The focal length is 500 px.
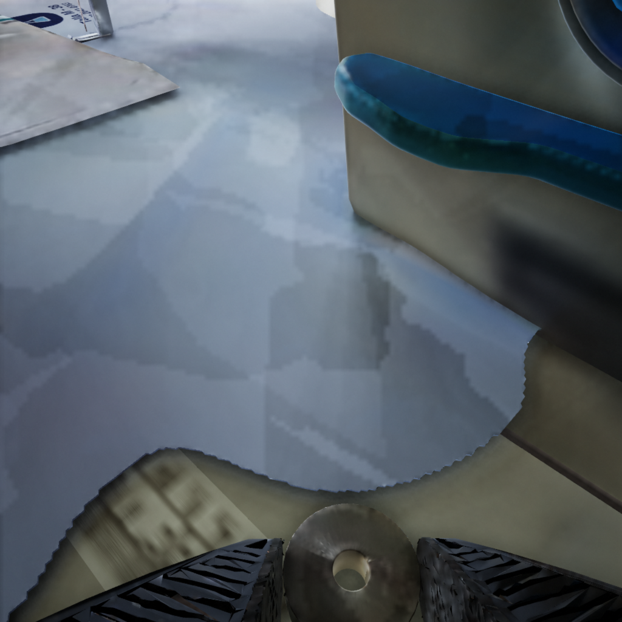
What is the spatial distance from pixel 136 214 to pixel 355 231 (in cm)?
8.4

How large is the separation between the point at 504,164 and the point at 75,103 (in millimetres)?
245

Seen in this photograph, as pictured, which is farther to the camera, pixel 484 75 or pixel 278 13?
pixel 278 13

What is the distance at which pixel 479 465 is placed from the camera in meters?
0.123

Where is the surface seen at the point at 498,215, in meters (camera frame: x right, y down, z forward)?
(0.052, -0.026, 0.139)

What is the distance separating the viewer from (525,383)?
5.56 inches

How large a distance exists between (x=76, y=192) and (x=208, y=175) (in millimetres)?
53

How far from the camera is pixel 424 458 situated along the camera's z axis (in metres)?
0.121

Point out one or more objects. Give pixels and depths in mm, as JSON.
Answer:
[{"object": "metal bobbin", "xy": [379, 553], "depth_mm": 82}, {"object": "large white pocket", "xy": [67, 90], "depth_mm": 272}]

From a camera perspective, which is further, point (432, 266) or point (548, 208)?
point (432, 266)

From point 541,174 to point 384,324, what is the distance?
0.071 m

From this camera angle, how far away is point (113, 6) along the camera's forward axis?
0.396 metres

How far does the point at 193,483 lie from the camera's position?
120 mm

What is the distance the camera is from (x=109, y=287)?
16.3 centimetres

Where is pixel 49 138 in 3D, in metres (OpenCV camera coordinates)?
(-0.124, -0.082, 0.238)

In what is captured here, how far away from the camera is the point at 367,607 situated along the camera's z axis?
0.076m

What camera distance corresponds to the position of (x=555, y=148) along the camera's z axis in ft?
0.284

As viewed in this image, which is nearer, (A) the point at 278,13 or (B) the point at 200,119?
(B) the point at 200,119
